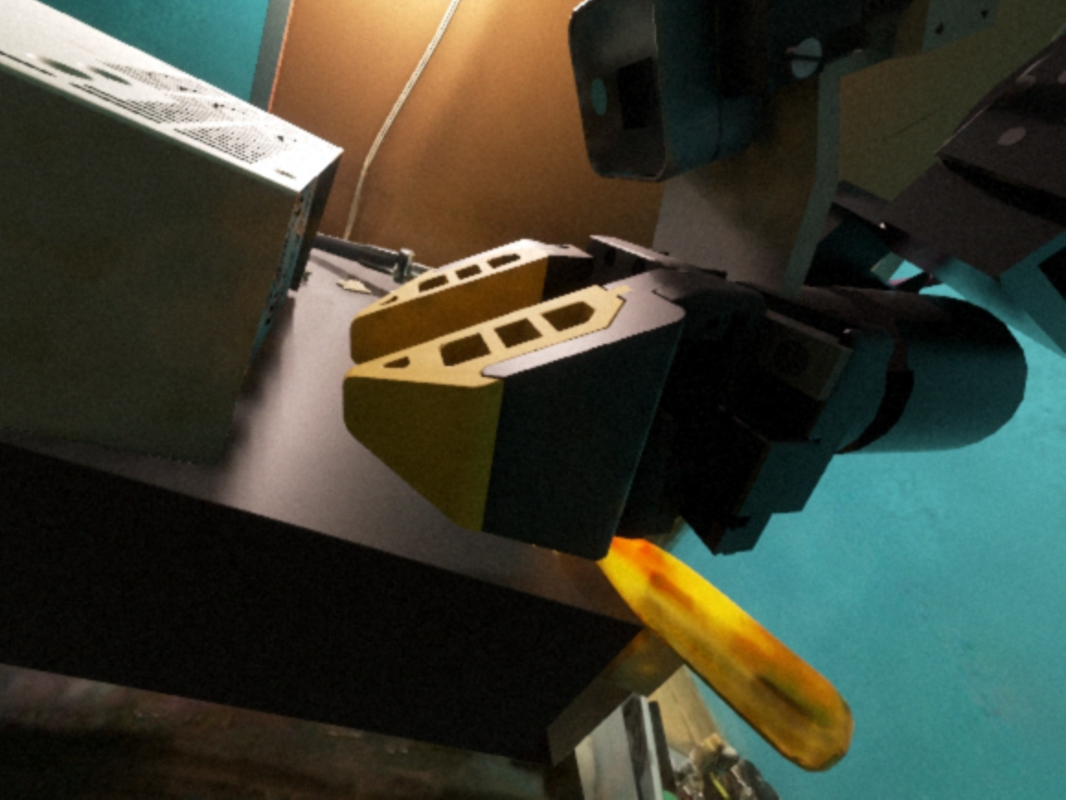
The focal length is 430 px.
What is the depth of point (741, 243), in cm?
10.8
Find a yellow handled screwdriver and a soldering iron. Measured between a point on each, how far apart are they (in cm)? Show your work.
Yellow handled screwdriver: pixel (701, 620), depth ~ 13.5 cm
Soldering iron: pixel (388, 263), depth ~ 31.9 cm
Difference in the image plane ~ 20.6 cm
Depth difference = 31.9 - 13.5 = 18.4 cm
Distance = sqrt(difference in the image plane**2 + depth difference**2) = sqrt(20.6**2 + 18.4**2) = 27.6 cm
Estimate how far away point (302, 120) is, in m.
0.480
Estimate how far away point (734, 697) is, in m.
0.128
